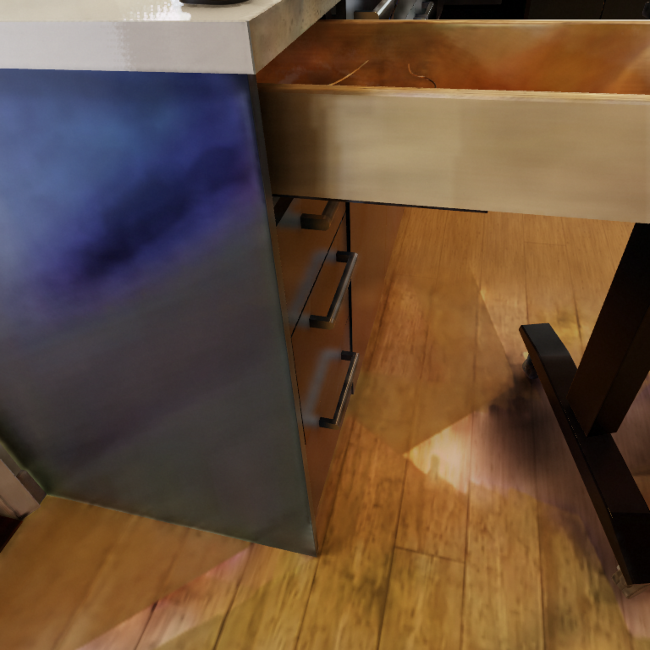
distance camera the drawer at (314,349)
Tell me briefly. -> Somewhere near 75.1cm.
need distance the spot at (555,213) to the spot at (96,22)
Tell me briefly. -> About 41.0cm, straight-line.
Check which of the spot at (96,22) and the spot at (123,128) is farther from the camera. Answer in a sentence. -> The spot at (123,128) is the more distant one.
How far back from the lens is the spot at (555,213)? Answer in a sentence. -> Its depth is about 46.1cm.
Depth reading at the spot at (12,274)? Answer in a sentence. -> I'd estimate 64.0cm.
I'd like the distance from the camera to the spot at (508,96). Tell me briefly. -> Around 40.7cm.
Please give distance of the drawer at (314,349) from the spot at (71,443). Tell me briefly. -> approx 50.3cm
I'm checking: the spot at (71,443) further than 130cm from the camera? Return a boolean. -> False
